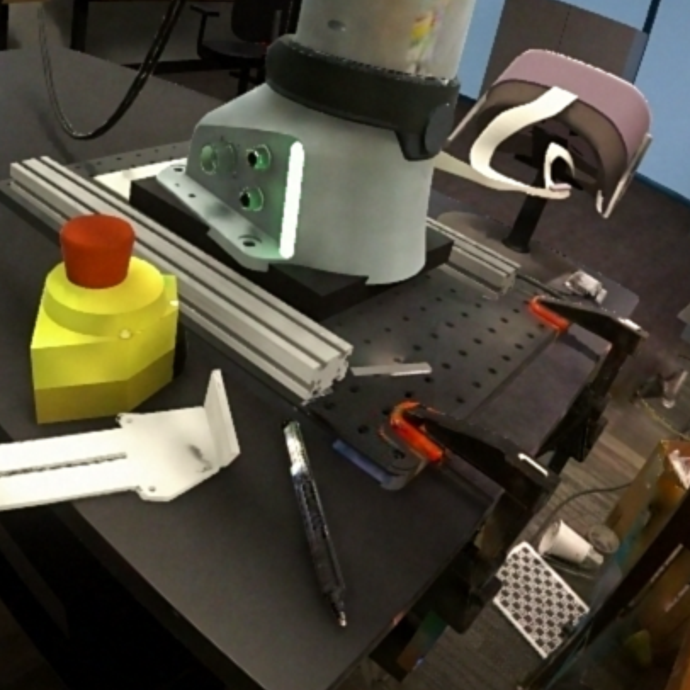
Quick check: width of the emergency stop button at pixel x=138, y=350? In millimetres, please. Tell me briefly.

Something like 80 mm.

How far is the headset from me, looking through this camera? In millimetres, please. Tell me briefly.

Roughly 541 mm.

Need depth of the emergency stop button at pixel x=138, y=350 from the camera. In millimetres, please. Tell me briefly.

342 mm from the camera.

